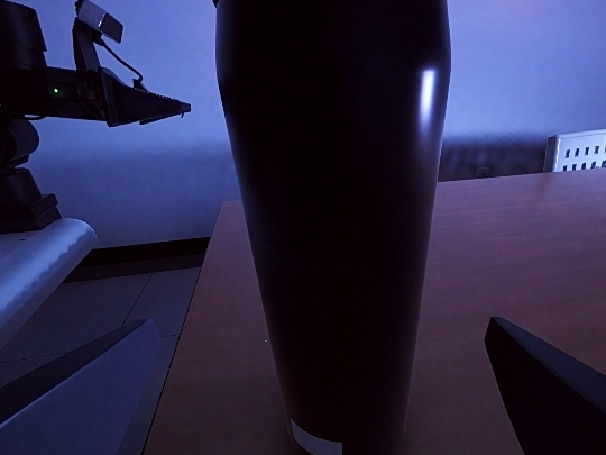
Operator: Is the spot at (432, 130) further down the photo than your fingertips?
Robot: no
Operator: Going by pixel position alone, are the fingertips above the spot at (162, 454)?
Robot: yes
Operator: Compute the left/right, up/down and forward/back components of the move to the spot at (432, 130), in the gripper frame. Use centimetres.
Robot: right 2.7, then up 5.0, then forward 2.2
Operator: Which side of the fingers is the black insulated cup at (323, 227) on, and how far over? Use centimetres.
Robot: left 0.1
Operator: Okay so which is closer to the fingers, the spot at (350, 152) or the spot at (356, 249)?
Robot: spot at (356, 249)
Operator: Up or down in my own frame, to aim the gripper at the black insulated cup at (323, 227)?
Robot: up
